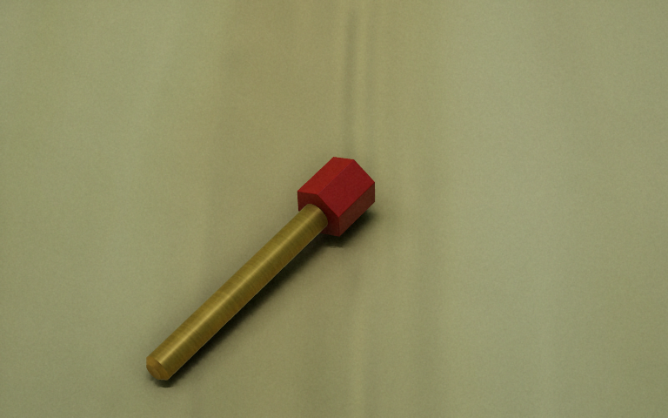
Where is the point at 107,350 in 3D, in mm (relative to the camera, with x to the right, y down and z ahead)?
(-59, 37, 470)

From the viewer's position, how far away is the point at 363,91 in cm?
53.7

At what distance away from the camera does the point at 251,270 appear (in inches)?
18.69

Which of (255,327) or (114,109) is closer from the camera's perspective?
(255,327)

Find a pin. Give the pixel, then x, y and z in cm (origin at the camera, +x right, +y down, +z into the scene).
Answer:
[327,192], at (-0.2, -0.4, 48.6)

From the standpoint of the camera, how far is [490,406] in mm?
461

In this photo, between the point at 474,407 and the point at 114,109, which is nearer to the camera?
the point at 474,407

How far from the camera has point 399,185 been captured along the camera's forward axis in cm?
51.2

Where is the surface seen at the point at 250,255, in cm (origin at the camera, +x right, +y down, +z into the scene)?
(-2.3, 1.3, 49.3)

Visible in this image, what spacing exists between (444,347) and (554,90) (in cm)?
10.4

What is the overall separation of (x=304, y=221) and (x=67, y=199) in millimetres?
71

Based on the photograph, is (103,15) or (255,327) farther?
(103,15)

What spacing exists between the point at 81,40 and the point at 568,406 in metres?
0.19

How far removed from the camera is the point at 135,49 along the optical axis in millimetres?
547

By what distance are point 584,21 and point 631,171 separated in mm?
64

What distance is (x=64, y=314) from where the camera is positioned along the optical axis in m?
0.48

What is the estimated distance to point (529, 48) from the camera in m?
0.55

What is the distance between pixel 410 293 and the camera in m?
0.48
